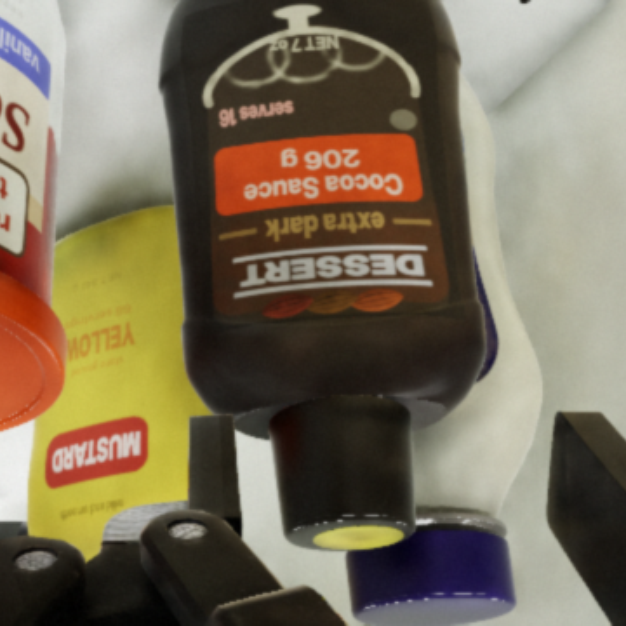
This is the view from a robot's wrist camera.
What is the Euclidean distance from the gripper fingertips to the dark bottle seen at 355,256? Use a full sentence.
Distance from the claw tips to the dark bottle seen at 355,256 is estimated at 7 centimetres.
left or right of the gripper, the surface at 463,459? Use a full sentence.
Aligning the TCP with the surface at 463,459 requires a shift to the right.
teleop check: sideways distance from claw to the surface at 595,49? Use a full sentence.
Measured left/right from the fingertips, the surface at 595,49 sits 8 centimetres to the right.
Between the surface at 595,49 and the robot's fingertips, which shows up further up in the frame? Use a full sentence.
The surface at 595,49 is further up in the frame.
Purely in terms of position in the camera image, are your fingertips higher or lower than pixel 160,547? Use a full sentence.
In the camera image, the fingertips appear higher than pixel 160,547.
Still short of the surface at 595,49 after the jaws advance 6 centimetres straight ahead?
Yes.
